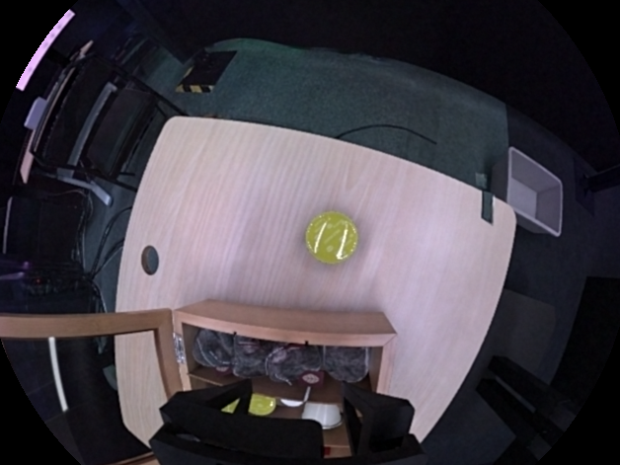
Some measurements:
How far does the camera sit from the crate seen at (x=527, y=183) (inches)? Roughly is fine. 28 in
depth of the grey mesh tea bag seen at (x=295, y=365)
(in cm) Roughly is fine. 20 cm
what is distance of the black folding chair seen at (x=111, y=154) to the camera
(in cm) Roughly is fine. 64 cm
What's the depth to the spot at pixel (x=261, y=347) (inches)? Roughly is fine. 8 in
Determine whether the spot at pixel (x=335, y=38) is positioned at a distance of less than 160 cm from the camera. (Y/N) Y
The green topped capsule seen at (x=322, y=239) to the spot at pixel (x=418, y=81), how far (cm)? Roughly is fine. 115 cm
